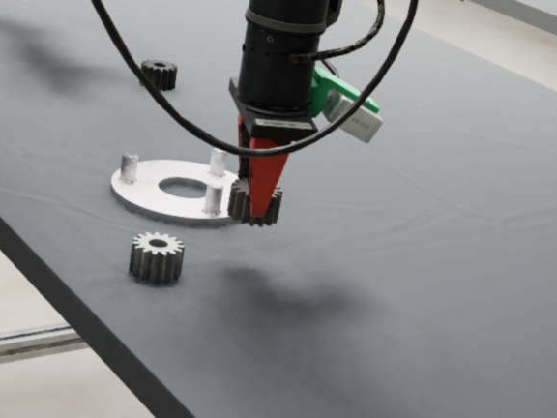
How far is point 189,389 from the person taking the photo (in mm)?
830

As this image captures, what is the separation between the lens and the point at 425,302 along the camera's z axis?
3.319 feet

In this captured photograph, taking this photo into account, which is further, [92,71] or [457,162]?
[92,71]

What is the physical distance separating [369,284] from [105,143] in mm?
352

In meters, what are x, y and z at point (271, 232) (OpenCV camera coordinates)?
(-0.006, 0.021, 1.095)

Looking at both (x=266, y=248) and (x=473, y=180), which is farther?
(x=473, y=180)

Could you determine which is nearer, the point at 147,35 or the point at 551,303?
the point at 551,303

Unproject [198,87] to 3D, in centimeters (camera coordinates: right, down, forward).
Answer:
(-9.5, -14.4, 145.8)

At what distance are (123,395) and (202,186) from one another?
1.448 m

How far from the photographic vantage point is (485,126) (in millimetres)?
1489

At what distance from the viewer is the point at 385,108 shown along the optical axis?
4.898 ft

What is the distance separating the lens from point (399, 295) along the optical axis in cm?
101.6

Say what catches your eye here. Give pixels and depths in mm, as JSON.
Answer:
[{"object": "metal gear", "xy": [163, 253], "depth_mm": 962}, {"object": "silver carrier plate", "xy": [145, 199], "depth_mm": 1099}]

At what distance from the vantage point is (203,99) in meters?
1.420

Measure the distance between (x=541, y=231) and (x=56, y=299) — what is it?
49.2cm

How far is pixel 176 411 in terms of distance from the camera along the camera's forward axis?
0.819m

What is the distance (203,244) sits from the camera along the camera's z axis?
105.0 cm

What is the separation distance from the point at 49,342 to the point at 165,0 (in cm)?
68.5
